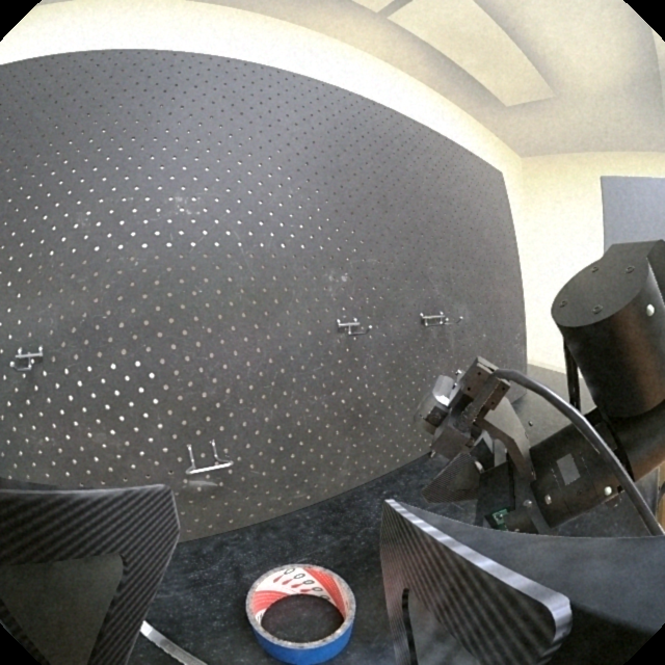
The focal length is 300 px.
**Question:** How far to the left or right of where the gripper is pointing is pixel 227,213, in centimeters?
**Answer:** 9.8 to the left

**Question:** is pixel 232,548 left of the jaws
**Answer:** yes

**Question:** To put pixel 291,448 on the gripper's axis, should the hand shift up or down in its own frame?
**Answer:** down

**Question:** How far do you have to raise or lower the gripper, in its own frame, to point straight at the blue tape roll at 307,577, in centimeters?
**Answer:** 16.1 down

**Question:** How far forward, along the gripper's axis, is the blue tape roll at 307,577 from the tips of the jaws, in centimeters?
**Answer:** 14.6

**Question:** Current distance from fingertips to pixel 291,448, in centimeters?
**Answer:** 28.3

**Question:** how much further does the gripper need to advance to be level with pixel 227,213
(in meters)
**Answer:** 0.226

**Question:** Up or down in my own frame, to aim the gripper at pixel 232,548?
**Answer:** down

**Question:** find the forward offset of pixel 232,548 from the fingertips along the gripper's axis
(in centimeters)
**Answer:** 20.2

